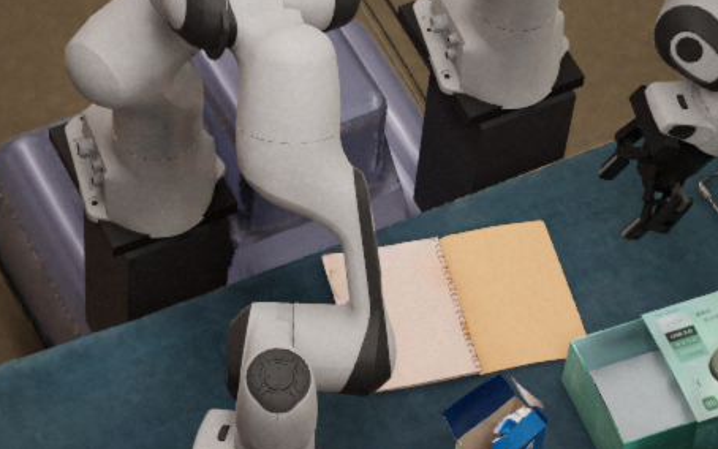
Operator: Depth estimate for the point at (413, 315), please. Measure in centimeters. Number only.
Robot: 370
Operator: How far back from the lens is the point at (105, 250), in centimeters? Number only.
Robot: 383
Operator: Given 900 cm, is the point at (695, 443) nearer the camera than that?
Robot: yes
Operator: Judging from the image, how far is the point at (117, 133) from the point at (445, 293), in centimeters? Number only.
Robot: 45
